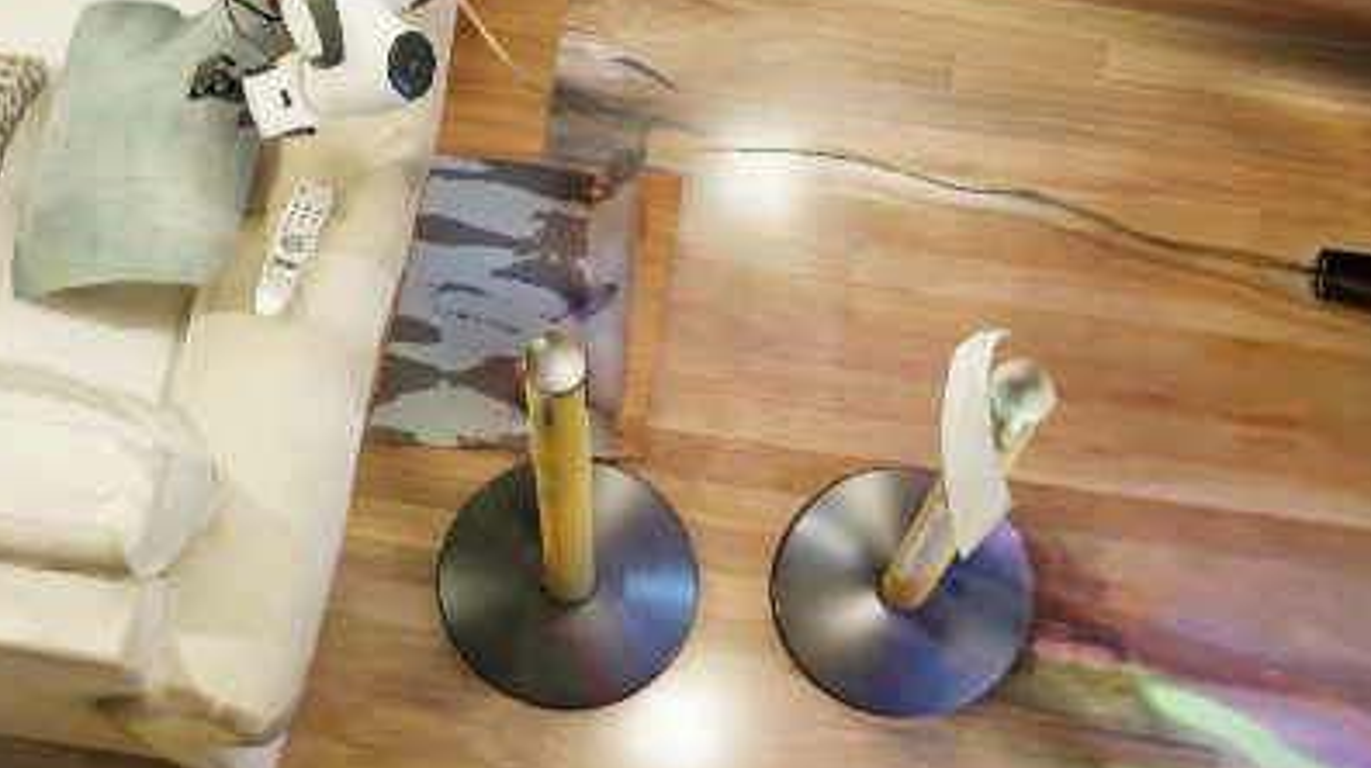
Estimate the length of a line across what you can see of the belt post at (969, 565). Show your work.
Actual span ≈ 30.9 cm
Edges: (869, 468), (1028, 623)
Apparent span = √((1028 - 869)² + (623 - 468)²) = 222 px
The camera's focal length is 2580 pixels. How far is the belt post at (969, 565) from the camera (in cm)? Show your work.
Distance = focal length · actual span / apparent span = 2580 · 30.9 / 222 = 359.1 cm
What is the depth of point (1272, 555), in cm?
363.9
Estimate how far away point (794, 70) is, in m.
3.798
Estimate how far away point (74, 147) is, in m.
3.004
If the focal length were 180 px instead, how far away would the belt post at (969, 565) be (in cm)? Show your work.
Distance = focal length · actual span / apparent span = 180 · 30.9 / 222 = 25.1 cm
